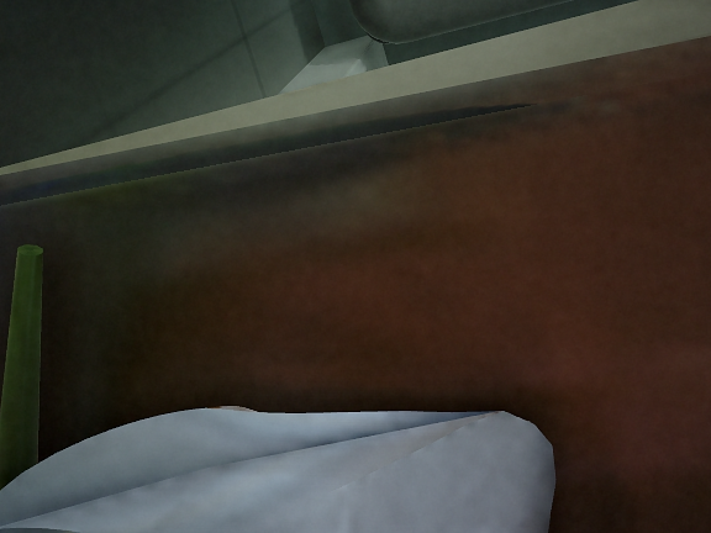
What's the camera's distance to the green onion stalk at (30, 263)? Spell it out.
One hundred eight millimetres
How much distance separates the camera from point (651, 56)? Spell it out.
One hundred eleven millimetres
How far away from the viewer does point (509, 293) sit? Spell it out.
One hundred eight millimetres
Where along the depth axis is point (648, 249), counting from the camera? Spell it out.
One hundred three millimetres
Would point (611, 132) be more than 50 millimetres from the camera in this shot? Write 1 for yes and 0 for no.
1
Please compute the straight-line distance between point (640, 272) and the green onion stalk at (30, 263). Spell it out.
Seventy-one millimetres
